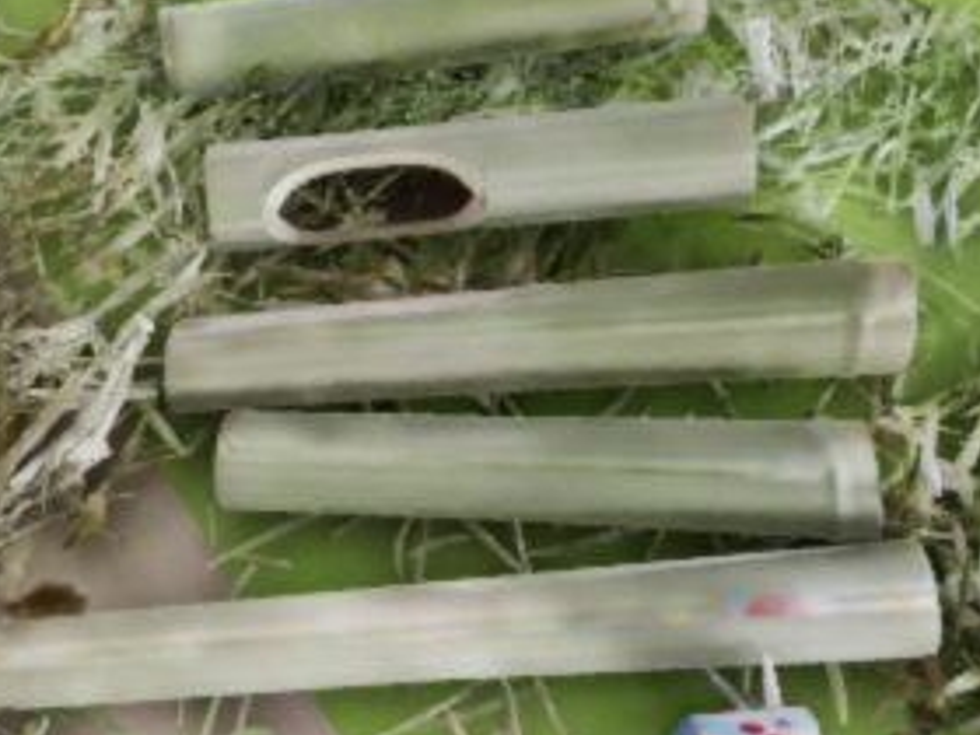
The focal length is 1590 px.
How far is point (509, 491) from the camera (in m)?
0.456
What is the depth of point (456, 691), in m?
0.457
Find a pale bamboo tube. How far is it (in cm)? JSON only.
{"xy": [838, 586], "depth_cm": 42.6}
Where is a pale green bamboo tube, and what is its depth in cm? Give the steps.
Location: (631, 138)
Edges: (207, 204), (755, 150)
Size in pixels = sqrt((755 - 207)^2 + (204 - 150)^2) = 551 px
Physical size: about 16.9 cm
Depth = focal length * physical size / size in pixels = 1590 * 16.9 / 551 = 48.8 cm
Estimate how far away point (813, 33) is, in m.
0.533
